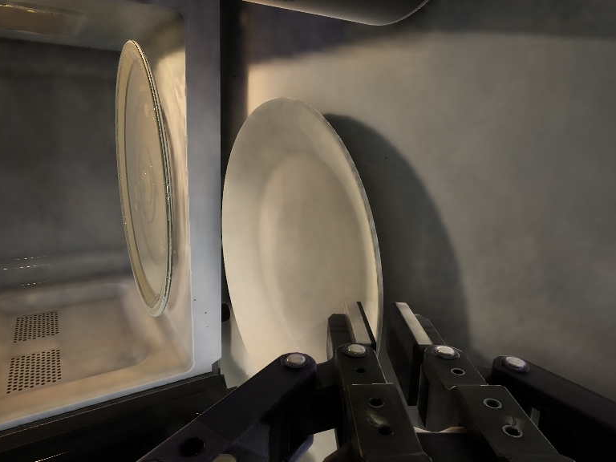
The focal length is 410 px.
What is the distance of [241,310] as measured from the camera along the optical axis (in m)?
0.32

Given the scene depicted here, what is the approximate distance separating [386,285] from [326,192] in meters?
0.06

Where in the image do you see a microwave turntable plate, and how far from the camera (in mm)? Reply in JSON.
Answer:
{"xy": [141, 149], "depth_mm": 418}

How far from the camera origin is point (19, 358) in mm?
386

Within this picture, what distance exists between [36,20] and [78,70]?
0.533ft

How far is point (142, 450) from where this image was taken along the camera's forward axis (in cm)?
29.3

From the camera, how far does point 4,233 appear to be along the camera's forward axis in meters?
0.49

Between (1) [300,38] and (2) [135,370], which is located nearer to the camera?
(1) [300,38]

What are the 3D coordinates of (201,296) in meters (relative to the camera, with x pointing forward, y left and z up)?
(0.347, 0.090, -0.055)

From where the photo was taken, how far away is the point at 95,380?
0.34 m

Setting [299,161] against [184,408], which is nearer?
[299,161]

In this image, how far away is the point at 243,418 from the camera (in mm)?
91

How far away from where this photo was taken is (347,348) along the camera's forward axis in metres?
0.12

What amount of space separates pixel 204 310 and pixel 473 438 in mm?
294

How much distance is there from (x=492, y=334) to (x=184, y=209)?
0.26 meters

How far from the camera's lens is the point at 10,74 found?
459 mm

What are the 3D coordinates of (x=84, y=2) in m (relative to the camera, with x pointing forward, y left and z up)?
(0.277, 0.150, 0.153)

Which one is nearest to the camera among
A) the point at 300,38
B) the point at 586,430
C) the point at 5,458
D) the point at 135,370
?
the point at 586,430
